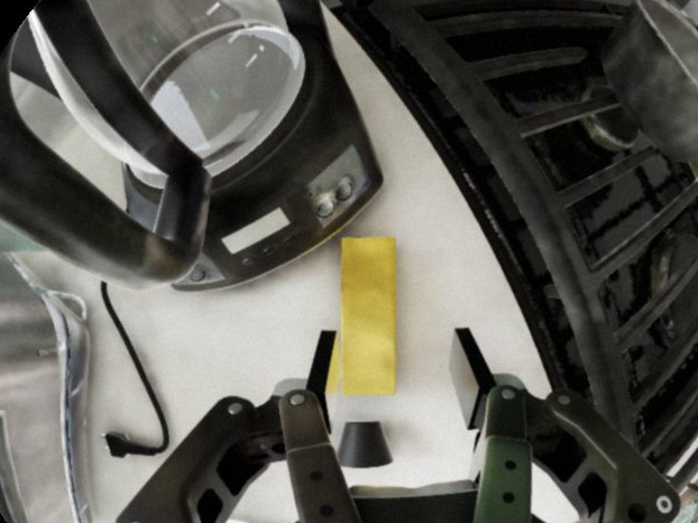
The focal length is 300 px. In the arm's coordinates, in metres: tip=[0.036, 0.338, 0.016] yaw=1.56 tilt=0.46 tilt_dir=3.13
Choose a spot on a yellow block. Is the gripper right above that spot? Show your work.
Yellow block: pixel (367, 275)
Spot straight below the gripper: (392, 342)
Gap right in the image ≈ -0.012 m
Gap up in the image ≈ 0.034 m
Image right, in the arm's axes = (cos(yaw), sin(yaw)) = (cos(1.56), sin(1.56)) = (0.011, 1.000)
Image up, in the arm's axes = (-sin(yaw), cos(yaw)) = (-1.000, 0.011)
Move = gap right × image right + gap up × image up = -0.012 × (0.011, 1.000) + 0.034 × (-1.000, 0.011) = (-0.034, -0.012) m
Goal = tip + move = (0.036, 0.338) + (-0.034, -0.012) = (0.002, 0.326) m
Distance to move = √((-0.034)² + (-0.012)²) = 0.036 m
Lined up (within 0.02 m)? 0.036 ≥ 0.02, so no
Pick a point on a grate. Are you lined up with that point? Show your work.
Grate: pixel (533, 208)
Spot straight below the gripper: (392, 342)
Gap right in the image ≈ 0.080 m
Gap up in the image ≈ 0.072 m
Image right, in the arm's axes = (cos(yaw), sin(yaw)) = (cos(1.56), sin(1.56)) = (0.011, 1.000)
Image up, in the arm's axes = (-sin(yaw), cos(yaw)) = (-1.000, 0.011)
Move = gap right × image right + gap up × image up = 0.080 × (0.011, 1.000) + 0.072 × (-1.000, 0.011) = (-0.071, 0.081) m
Goal = tip + move = (0.036, 0.338) + (-0.071, 0.081) = (-0.035, 0.419) m
Distance to move = √((-0.071)² + 0.081²) = 0.108 m
Lined up (within 0.02 m)? 0.108 ≥ 0.02, so no
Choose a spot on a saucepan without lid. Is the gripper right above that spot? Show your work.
Saucepan without lid: pixel (683, 138)
Spot straight below the gripper: (392, 342)
Gap right in the image ≈ 0.217 m
Gap up in the image ≈ 0.132 m
Image right, in the arm's axes = (cos(yaw), sin(yaw)) = (cos(1.56), sin(1.56)) = (0.011, 1.000)
Image up, in the arm's axes = (-sin(yaw), cos(yaw)) = (-1.000, 0.011)
Move = gap right × image right + gap up × image up = 0.217 × (0.011, 1.000) + 0.132 × (-1.000, 0.011) = (-0.130, 0.218) m
Goal = tip + move = (0.036, 0.338) + (-0.130, 0.218) = (-0.094, 0.556) m
Distance to move = √((-0.130)² + 0.218²) = 0.254 m
Lined up (within 0.02 m)? 0.254 ≥ 0.02, so no
